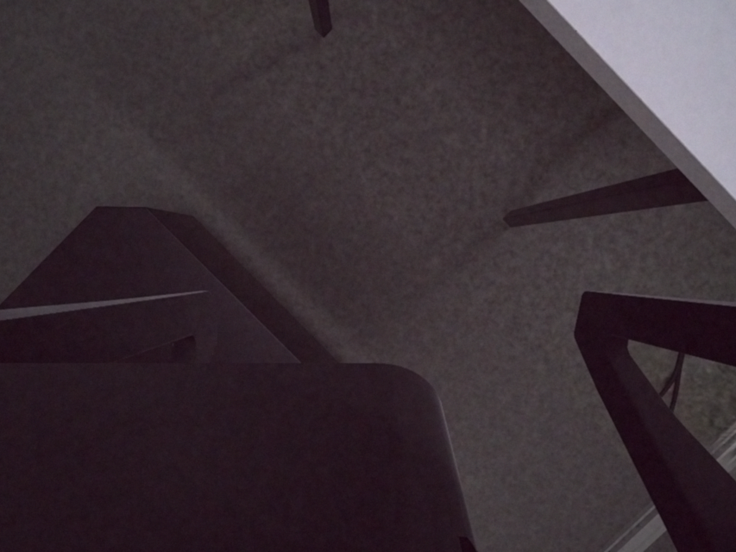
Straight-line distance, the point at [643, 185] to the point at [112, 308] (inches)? About 22.9 in.
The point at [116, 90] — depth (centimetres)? About 98.3 cm.
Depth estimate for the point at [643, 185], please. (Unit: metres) About 0.511 m.
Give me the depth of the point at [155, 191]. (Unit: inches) About 39.3 in.
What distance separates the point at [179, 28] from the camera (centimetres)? About 97.5 cm.
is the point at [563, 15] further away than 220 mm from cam Yes.
